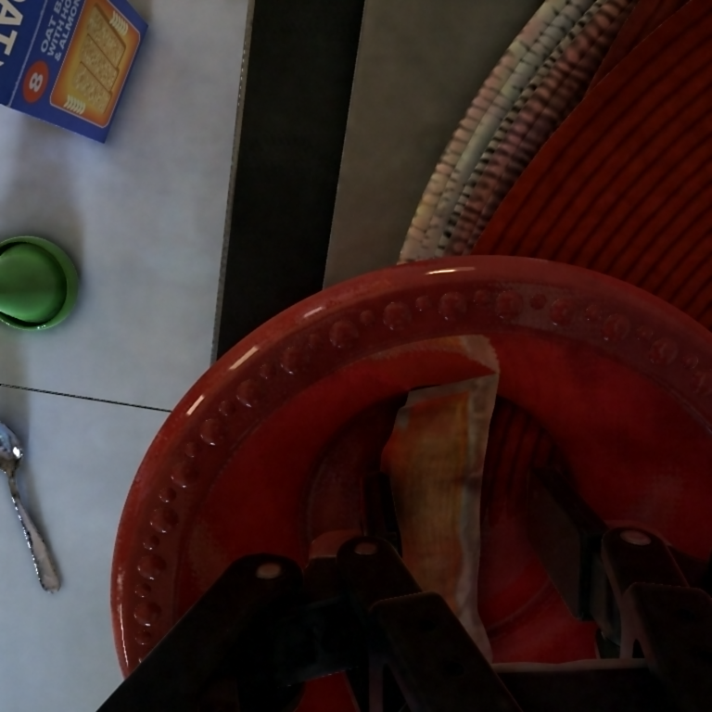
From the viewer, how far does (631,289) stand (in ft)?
0.388

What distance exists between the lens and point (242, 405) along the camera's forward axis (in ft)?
0.387

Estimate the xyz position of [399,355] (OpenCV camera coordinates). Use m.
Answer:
(0.009, 0.000, 0.125)

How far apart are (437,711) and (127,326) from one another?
45.0 cm

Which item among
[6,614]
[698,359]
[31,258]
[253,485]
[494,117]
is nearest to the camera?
[698,359]

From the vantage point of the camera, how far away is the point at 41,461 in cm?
49.8

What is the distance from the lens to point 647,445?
141 mm

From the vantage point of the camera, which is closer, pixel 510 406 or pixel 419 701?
pixel 419 701

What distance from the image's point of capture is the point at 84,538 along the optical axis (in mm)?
513

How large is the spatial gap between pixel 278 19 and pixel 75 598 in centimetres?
51.3

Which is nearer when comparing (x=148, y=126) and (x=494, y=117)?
(x=494, y=117)

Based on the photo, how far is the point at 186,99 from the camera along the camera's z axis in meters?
0.448

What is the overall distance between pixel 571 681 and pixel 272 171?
0.140m

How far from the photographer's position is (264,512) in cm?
15.3

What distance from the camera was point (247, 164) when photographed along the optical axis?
6.74 inches

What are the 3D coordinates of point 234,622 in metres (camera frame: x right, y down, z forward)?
(-0.019, 0.042, 0.098)

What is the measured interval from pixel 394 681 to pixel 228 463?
50 mm
